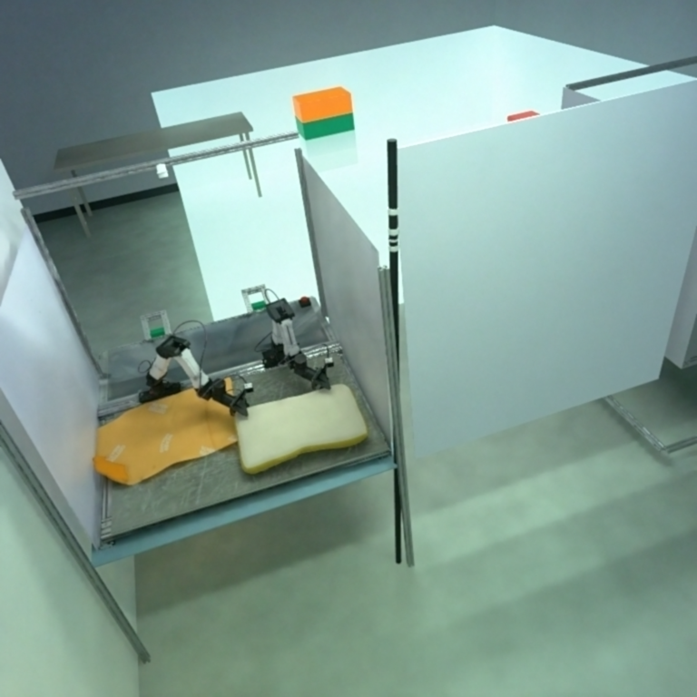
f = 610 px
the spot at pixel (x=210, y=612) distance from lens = 2.81 m.
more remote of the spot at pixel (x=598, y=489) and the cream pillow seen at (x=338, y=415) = The spot at pixel (x=598, y=489).
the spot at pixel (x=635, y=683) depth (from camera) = 2.36 m.
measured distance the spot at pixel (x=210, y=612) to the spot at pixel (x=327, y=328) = 1.48 m.
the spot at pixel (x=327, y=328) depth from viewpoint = 3.19 m.
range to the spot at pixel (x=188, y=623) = 2.78 m.
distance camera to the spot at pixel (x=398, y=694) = 2.43 m.
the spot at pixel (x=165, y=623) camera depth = 2.79 m.
